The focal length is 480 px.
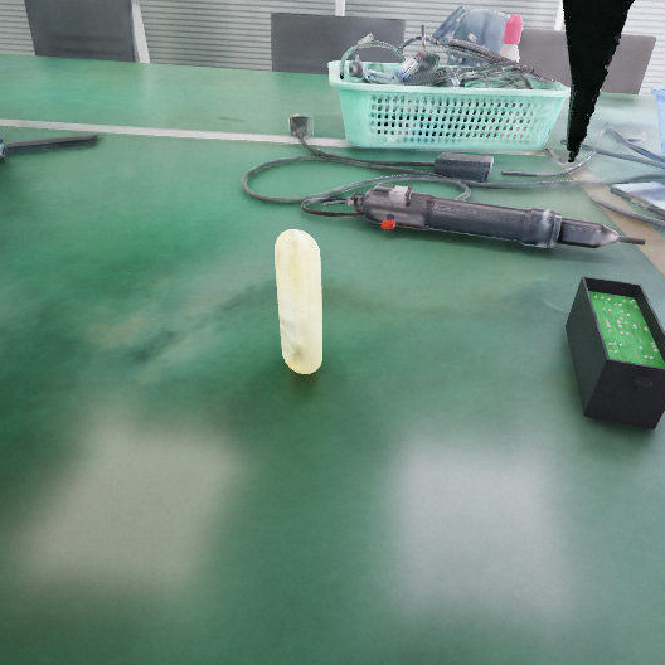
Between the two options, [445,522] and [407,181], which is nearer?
[445,522]

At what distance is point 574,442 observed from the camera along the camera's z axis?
0.27 m

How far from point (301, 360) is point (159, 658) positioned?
15.3 centimetres

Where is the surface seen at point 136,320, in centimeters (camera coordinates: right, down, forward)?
(-14.3, -0.9, 36.5)

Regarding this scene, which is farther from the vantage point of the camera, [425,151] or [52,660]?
[425,151]

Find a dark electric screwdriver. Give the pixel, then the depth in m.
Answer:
[384, 204], 0.493 m

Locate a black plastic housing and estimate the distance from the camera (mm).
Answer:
[617,380], 266 mm

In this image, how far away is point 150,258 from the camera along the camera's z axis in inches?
17.51

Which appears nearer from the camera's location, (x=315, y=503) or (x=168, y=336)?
(x=315, y=503)

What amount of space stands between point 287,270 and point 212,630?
16.4cm

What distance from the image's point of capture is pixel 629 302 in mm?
327

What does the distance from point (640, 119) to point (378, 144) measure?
70.7cm

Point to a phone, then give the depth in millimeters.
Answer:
[654,198], 580 millimeters

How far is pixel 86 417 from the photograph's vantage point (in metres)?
0.28

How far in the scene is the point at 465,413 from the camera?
11.36 inches

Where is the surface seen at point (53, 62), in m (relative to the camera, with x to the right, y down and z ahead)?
(-0.833, -0.811, 1.465)

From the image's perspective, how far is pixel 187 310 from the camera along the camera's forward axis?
376 millimetres

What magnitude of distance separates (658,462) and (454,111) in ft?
2.15

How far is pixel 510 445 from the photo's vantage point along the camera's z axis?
0.882 ft

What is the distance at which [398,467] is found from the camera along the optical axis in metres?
0.26
